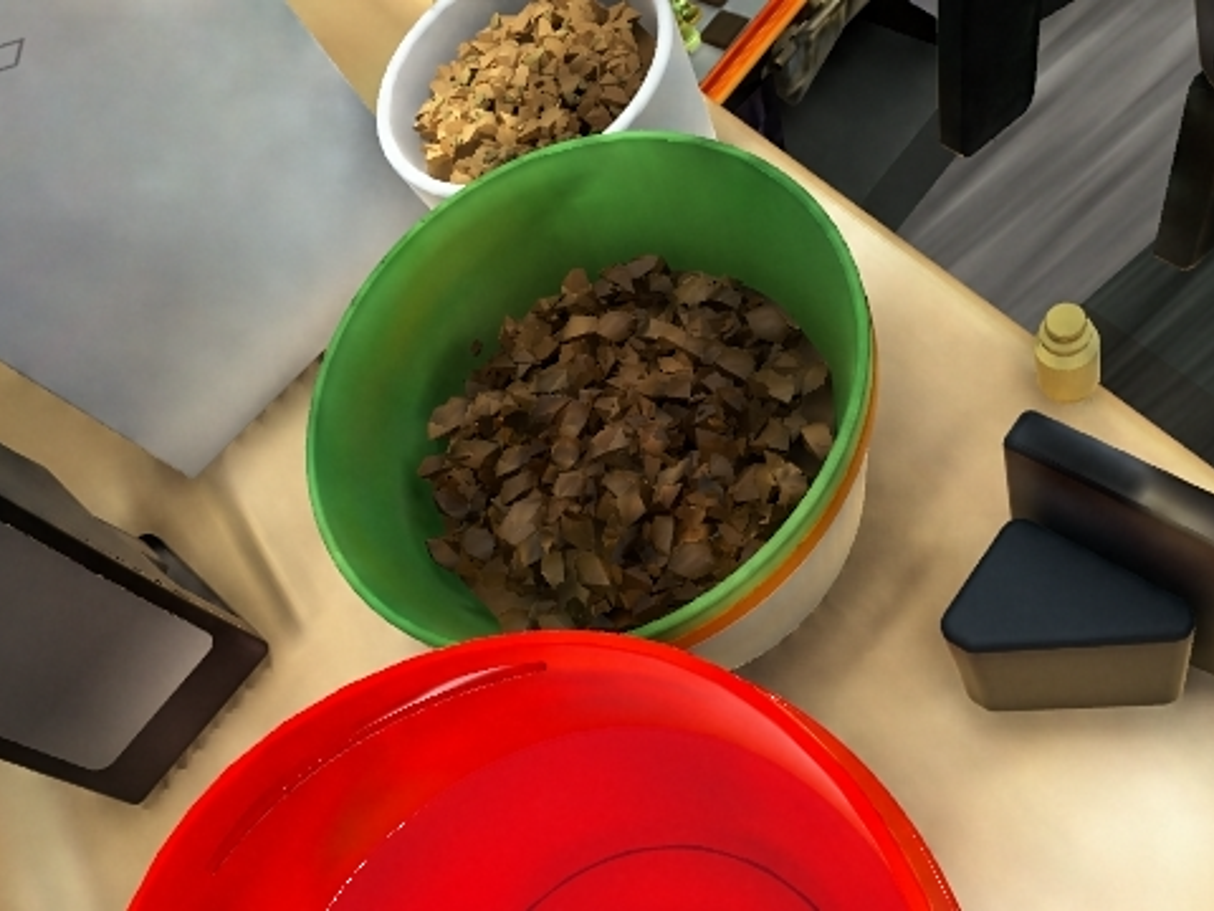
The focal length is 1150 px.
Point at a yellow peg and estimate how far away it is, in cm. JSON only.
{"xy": [1058, 335], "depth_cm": 24.3}
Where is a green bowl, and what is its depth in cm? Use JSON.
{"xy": [722, 206], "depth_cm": 25.6}
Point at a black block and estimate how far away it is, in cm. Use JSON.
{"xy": [1091, 588], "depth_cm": 19.8}
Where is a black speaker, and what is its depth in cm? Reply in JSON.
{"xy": [1, 598], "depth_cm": 24.0}
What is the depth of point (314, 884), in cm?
21.5
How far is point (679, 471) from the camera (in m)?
0.25
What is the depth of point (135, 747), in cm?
28.0
